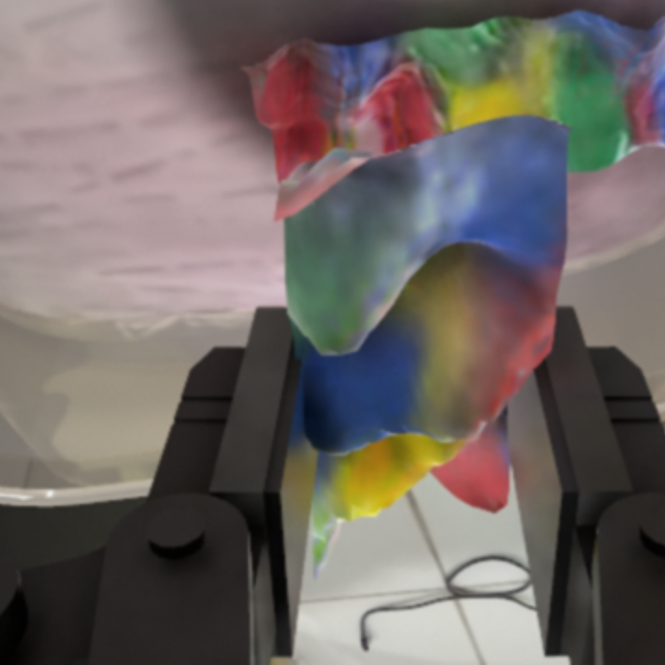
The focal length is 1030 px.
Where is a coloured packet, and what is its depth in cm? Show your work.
Location: (441, 354)
Edge pixels: (302, 359), (553, 332)
Apparent span = √((553 - 302)² + (359 - 332)²) = 252 px
Physical span ≈ 2.8 cm
Depth = focal length · physical span / apparent span = 1030 · 2.8 / 252 = 11.4 cm
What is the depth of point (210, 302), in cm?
22.4
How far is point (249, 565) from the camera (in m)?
0.085
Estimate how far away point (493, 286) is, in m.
0.111
